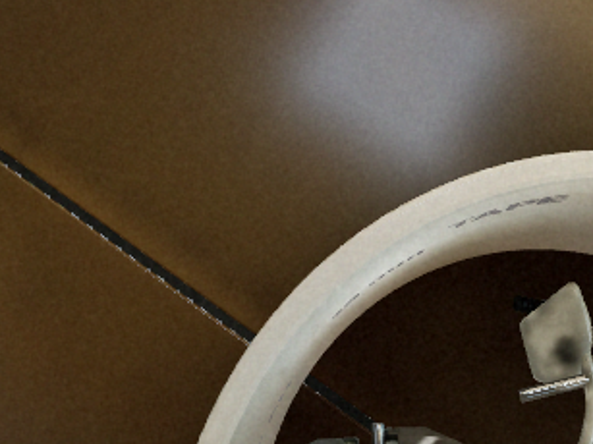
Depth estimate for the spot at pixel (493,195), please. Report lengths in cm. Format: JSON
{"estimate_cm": 9.4}
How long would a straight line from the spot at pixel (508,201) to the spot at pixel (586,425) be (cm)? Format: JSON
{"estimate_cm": 2.8}
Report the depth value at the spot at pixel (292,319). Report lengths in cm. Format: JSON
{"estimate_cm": 9.4}
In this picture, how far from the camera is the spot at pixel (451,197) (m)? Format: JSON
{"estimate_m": 0.094}
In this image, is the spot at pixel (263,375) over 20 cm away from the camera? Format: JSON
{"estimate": false}
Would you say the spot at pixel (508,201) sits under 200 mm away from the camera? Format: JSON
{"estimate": true}
